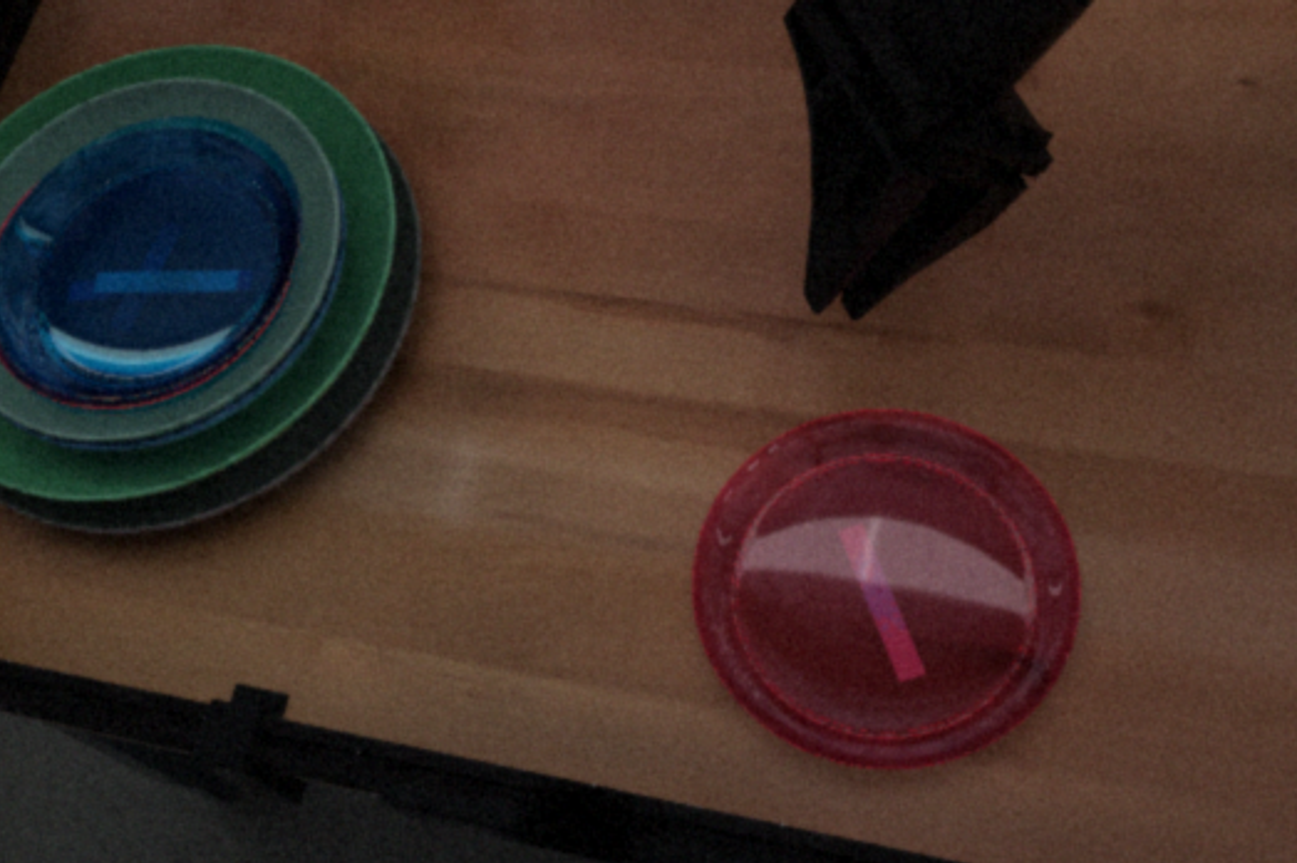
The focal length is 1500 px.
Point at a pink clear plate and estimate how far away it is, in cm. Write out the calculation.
Location: (827, 623)
Edge pixels: (692, 588), (1080, 588)
Apparent span = 1080 − 692 = 388 px
True span ≈ 15.8 cm
Distance from the camera = focal length × true span ÷ apparent span = 1500 × 15.8 ÷ 388 = 61.1 cm
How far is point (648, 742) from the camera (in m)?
0.626
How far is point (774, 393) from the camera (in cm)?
68.3
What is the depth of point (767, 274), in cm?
70.9
